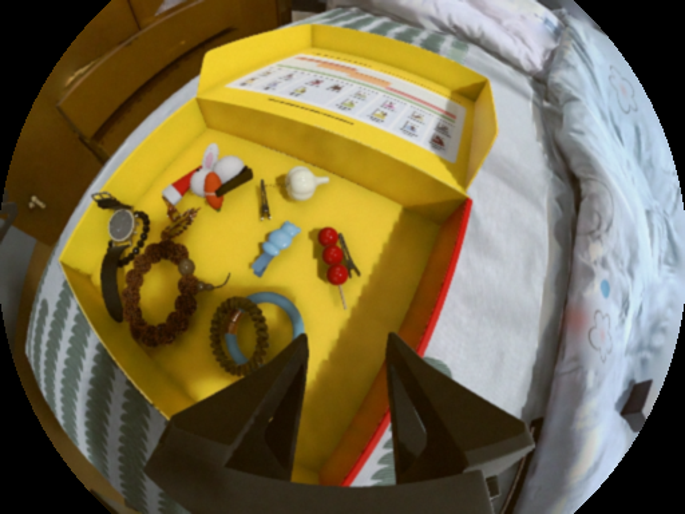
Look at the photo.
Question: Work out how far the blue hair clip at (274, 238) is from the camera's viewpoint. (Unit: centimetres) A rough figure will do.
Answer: 19 cm.

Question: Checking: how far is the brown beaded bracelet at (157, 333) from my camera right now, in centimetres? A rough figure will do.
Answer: 15 cm.

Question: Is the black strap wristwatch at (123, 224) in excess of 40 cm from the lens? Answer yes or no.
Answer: No.

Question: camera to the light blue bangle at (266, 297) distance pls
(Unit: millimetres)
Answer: 180 mm.

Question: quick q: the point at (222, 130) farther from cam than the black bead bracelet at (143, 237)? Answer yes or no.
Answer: Yes.

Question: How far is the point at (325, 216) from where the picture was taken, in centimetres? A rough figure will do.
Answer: 22 cm.

